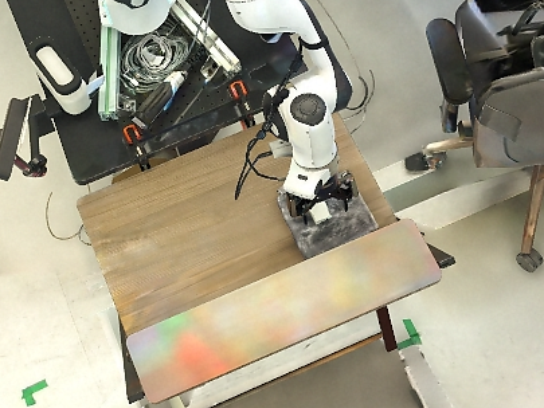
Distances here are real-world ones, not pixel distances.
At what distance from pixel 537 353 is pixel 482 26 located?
0.89 meters

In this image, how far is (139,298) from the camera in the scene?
7.164 ft

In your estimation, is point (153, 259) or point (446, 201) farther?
point (446, 201)

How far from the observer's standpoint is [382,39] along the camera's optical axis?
325.2 centimetres

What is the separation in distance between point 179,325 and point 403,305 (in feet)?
3.36

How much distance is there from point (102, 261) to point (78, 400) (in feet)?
2.46

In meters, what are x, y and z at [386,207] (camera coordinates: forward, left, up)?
(2.236, -0.247, -0.007)

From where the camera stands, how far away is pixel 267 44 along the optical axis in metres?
2.43

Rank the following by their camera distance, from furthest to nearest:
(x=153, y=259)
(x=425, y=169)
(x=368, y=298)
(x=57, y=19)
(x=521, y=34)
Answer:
(x=425, y=169)
(x=521, y=34)
(x=57, y=19)
(x=153, y=259)
(x=368, y=298)

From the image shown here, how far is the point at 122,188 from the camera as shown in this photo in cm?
229.5

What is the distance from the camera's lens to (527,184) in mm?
3010

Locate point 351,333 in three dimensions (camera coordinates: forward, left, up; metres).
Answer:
(2.856, -0.219, -0.358)

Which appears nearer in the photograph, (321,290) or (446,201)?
(321,290)

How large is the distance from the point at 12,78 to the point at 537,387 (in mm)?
1856

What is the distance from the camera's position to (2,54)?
332.6cm

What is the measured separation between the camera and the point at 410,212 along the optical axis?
9.832 ft

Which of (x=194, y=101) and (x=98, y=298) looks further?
(x=98, y=298)

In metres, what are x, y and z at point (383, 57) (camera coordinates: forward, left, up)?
(3.225, -0.349, 0.461)

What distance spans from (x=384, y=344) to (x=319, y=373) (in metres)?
0.20

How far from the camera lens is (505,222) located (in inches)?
116.74

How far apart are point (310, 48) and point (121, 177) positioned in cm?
121.3

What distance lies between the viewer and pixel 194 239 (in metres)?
2.23

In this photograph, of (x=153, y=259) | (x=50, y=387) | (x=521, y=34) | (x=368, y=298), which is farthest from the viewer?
(x=50, y=387)
